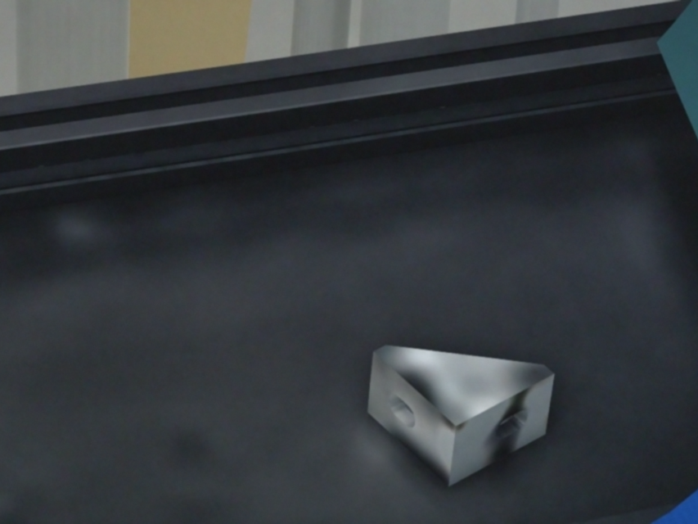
distance camera the corner bracket at pixel (438, 411)
Round it.
Estimated at 66cm.
Estimate how far the corner bracket at pixel (438, 411) lies from the point at (21, 335) in the physical scene. Round it.
Looks like 10cm.
100cm: is the point at (637, 487) farther than that from the camera?
no
Work out how far the point at (249, 187) is from the camera's viewpoint. Round it.
About 74cm.
